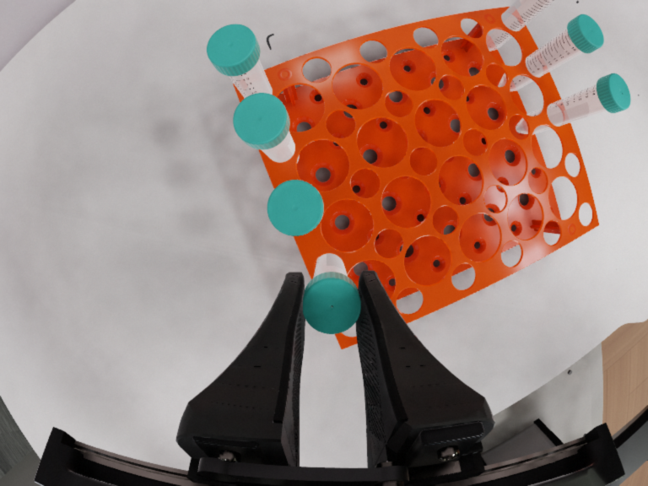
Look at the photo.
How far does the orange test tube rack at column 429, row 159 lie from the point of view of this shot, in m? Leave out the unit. 0.226
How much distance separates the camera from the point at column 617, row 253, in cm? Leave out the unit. 24.3
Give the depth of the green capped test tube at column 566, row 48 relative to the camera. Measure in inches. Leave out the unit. 5.1
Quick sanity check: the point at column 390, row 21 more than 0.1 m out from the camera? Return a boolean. True
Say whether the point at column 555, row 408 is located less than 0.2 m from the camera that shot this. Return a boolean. False
